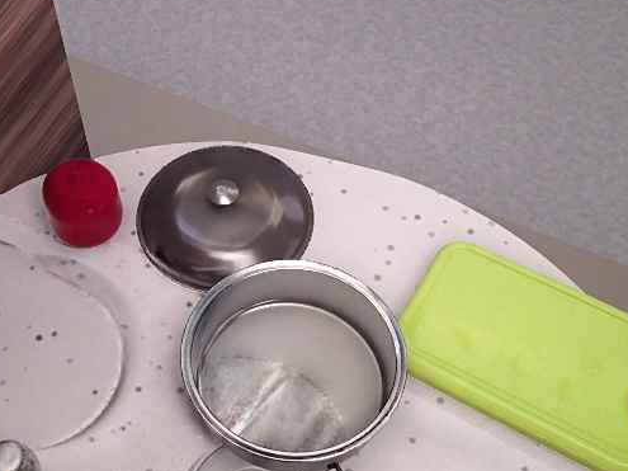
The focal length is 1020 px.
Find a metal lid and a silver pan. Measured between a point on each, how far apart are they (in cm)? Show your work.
Metal lid: pixel (201, 215), depth: about 52.4 cm
Silver pan: pixel (296, 328), depth: about 49.3 cm
Gap in the image plane: about 7.0 cm
Depth gap = 52.4 - 49.3 = 3.1 cm
Total distance = sqrt(gap in the image plane^2 + depth gap^2) = sqrt(7.0^2 + 3.1^2) = 7.7 cm
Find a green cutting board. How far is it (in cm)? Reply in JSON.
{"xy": [575, 342], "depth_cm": 47.1}
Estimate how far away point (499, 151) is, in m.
1.233
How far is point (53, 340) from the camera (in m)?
0.501
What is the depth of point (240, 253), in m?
0.512
